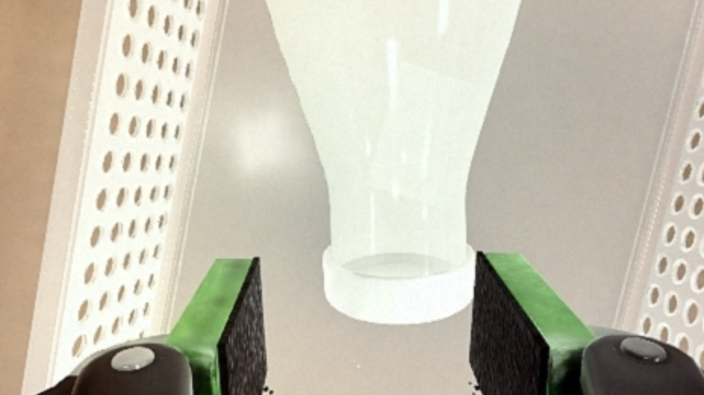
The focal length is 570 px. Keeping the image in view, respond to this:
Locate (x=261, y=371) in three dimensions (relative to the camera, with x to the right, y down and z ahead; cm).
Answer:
(-1.6, 3.1, 10.0)

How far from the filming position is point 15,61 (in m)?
0.236

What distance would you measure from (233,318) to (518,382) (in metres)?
0.040

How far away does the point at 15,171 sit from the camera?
0.240m

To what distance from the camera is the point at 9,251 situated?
24.2 centimetres

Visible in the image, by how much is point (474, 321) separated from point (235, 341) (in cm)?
4.8

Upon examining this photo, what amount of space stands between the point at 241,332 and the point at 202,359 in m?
0.013

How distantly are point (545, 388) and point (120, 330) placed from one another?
177 mm

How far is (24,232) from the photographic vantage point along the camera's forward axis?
24.1 centimetres

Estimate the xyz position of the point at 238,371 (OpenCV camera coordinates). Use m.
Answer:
(-0.016, 0.024, 0.079)

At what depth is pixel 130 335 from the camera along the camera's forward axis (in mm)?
218

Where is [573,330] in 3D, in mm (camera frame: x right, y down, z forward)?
(28, 17, 74)

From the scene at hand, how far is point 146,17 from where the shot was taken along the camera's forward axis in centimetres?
18.1

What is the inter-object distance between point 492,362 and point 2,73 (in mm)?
235

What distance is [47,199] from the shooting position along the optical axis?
9.44 inches

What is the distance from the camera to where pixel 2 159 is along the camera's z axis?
0.786ft

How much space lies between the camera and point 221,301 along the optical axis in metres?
0.084
